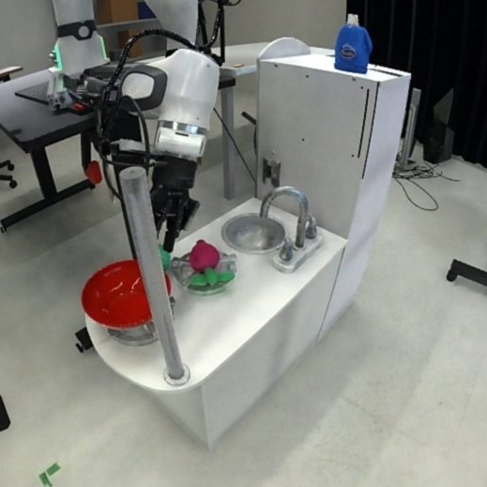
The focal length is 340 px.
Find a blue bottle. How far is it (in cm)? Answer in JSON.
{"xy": [357, 50], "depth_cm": 57.3}
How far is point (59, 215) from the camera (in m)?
1.75
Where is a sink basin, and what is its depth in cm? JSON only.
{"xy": [242, 238], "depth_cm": 87.5}
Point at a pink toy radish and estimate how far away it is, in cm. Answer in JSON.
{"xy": [200, 261], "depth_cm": 65.9}
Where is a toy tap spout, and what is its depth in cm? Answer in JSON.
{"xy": [275, 190], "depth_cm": 66.1}
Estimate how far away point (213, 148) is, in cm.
235.3
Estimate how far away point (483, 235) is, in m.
1.39
